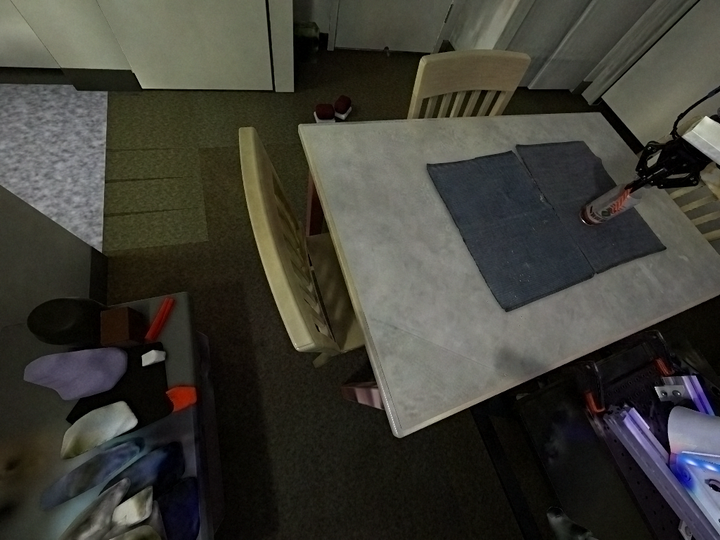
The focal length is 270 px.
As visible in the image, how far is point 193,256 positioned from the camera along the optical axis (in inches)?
49.50

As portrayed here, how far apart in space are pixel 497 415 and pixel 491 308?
656 mm

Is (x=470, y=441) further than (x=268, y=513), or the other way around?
(x=470, y=441)

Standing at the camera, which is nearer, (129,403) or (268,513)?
(129,403)

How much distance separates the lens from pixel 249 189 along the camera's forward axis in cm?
43.3

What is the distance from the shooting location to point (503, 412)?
0.98 meters

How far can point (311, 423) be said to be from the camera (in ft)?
3.59

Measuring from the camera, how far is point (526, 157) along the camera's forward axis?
84.4cm

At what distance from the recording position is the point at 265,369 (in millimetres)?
1135

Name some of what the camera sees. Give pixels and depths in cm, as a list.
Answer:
- placemat [563, 169]: 86.0 cm
- chair [436, 82]: 78.9 cm
- blue cloth [502, 251]: 67.3 cm
- purple cloth [89, 365]: 60.2 cm

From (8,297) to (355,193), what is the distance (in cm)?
97.2

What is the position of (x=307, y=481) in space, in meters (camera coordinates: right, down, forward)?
(-0.199, 0.803, 1.017)

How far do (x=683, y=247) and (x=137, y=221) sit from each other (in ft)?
6.94

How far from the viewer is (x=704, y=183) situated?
0.94 metres

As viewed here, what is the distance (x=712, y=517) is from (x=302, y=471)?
3.487ft

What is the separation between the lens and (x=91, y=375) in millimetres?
598

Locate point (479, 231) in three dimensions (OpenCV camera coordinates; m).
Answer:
(0.304, -0.098, 0.682)

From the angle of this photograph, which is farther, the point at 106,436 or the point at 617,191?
the point at 617,191
